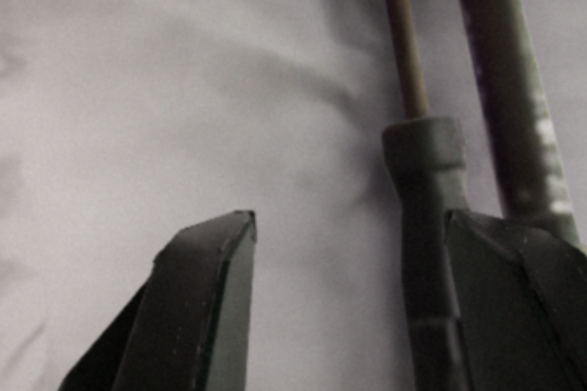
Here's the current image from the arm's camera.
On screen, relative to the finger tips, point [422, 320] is lower.
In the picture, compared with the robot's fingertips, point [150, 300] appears lower.
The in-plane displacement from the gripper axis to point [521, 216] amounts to 4 centimetres to the right and 2 centimetres down.
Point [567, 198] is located 7 centimetres from the end effector's fingertips.
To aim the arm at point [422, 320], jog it 2 centimetres to the right and 4 centimetres down.
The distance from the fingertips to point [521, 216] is 6 centimetres.
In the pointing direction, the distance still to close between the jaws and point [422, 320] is 2 centimetres.
